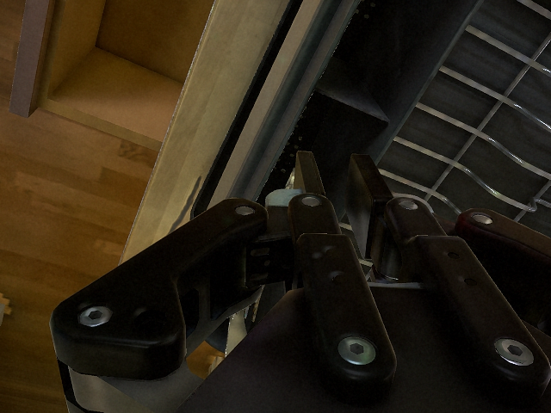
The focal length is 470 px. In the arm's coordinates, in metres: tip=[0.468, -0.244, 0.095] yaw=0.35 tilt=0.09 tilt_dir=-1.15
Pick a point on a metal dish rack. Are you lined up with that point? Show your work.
Metal dish rack: pixel (532, 207)
Spot straight below the gripper: (308, 101)
Error right in the image ≈ 0.203 m
Error up in the image ≈ -0.109 m
Image right, in the arm's axes = (cos(yaw), sin(yaw)) = (cos(0.35), sin(0.35)) = (0.939, 0.343)
Image up, in the arm's axes = (-sin(yaw), cos(yaw)) = (-0.343, 0.939)
Move = error right × image right + error up × image up = 0.203 × (0.939, 0.343) + (-0.109) × (-0.343, 0.939) = (0.228, -0.033) m
New position = tip + move = (0.468, -0.244) + (0.228, -0.033) = (0.696, -0.277) m
Distance to move = √(0.228² + (-0.033)²) = 0.230 m
Lined up (within 0.02 m)? 0.230 ≥ 0.02, so no
